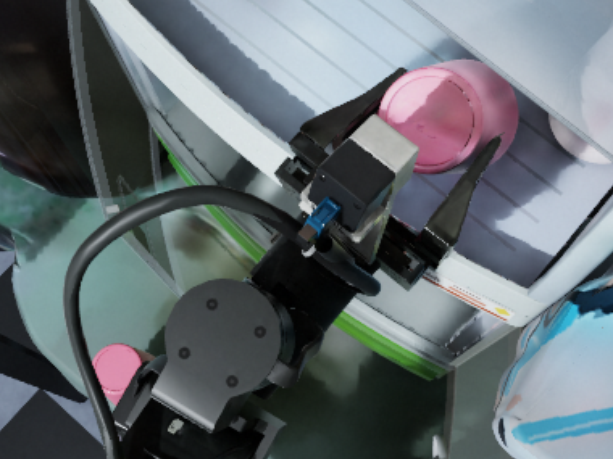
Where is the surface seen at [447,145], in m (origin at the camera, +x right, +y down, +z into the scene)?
(0.080, -0.048, 0.472)

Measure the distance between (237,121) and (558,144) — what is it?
0.789ft

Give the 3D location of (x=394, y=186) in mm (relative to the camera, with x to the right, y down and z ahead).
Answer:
(42, -21, 398)

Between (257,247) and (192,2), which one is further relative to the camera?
(257,247)

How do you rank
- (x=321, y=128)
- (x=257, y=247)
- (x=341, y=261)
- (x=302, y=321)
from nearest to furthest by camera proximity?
(x=341, y=261)
(x=302, y=321)
(x=321, y=128)
(x=257, y=247)

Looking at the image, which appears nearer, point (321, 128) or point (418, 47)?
point (321, 128)

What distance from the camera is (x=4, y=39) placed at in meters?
0.80

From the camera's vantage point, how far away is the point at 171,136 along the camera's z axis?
3.221 ft

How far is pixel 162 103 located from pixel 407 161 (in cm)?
62.6

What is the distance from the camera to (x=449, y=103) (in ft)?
1.53

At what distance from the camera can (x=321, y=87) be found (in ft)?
2.10

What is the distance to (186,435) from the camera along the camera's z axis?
45.8cm

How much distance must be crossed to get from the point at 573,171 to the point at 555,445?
240 millimetres

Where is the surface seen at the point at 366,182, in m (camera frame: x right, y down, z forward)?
(0.028, -0.021, 0.382)

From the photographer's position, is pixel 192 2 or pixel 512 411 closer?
pixel 512 411

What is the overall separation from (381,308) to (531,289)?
38.9 centimetres

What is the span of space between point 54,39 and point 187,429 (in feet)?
1.69

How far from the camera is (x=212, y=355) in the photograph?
39.1cm

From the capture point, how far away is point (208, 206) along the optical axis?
111.6cm

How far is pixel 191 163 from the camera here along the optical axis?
3.192ft

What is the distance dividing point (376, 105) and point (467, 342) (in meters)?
0.40

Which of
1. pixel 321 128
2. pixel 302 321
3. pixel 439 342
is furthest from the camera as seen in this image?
pixel 439 342

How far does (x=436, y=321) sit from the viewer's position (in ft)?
3.03
